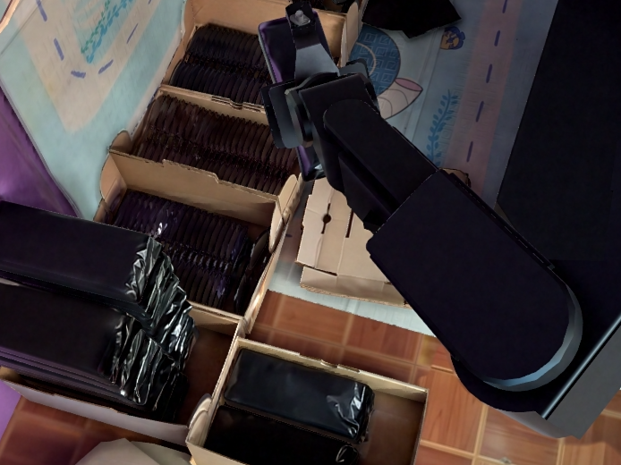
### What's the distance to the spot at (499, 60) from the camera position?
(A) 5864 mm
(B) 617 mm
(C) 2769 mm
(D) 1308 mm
(D) 1308 mm

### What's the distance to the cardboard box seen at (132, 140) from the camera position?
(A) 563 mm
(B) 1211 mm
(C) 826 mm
(B) 1211 mm

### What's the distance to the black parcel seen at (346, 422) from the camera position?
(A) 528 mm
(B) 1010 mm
(B) 1010 mm

